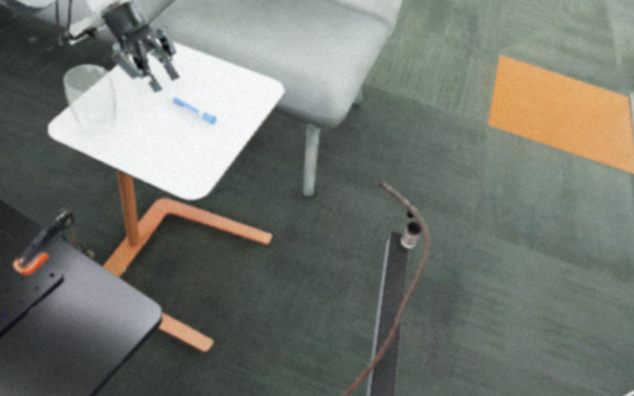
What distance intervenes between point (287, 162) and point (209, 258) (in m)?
0.503

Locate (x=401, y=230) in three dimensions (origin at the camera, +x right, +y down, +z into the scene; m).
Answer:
(0.295, 0.114, 1.890)

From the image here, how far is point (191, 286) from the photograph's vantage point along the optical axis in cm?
162.6

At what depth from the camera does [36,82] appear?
2077mm

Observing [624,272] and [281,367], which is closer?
[281,367]

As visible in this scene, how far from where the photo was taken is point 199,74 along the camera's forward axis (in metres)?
1.280

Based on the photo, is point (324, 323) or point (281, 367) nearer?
point (281, 367)

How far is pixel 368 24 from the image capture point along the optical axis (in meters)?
1.900

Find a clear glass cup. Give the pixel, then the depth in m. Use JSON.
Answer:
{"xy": [90, 81], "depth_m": 1.094}

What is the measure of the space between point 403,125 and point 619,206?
3.003 feet

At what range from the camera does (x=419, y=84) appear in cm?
245.4

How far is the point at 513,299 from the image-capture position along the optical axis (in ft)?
5.823

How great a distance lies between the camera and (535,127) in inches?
94.00

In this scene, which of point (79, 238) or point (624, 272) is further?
point (624, 272)

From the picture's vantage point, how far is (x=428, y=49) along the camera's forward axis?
2.642 m

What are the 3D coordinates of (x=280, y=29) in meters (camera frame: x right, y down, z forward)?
(-0.116, -0.534, 1.765)

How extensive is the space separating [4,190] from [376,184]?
1.231 m

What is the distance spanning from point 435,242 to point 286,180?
1.865ft
